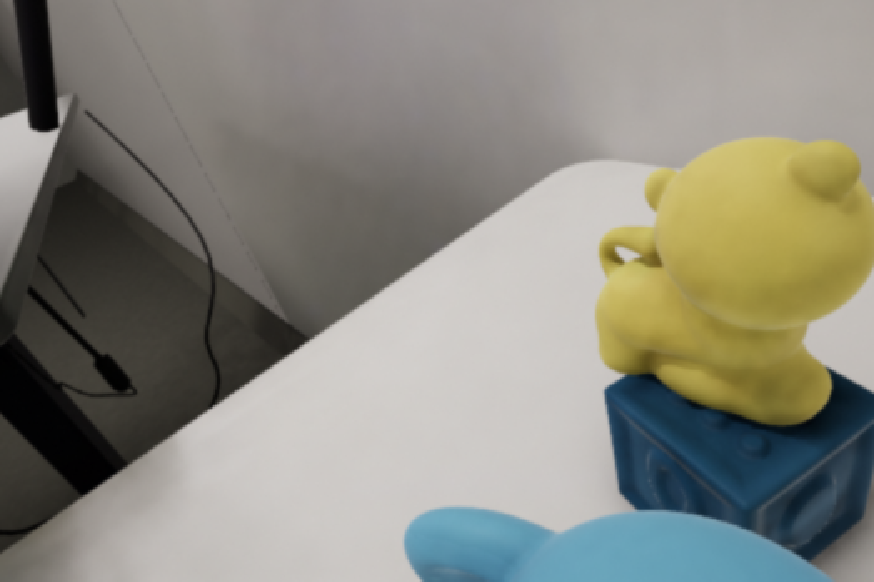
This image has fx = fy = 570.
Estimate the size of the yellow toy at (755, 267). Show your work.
Real span ≈ 5.7 cm
Edge pixels: (635, 226), (848, 300)
Apparent span = √((848 − 635)² + (300 − 226)²) = 225 px
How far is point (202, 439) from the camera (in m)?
0.297
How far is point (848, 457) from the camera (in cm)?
16.0
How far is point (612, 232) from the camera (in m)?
0.172
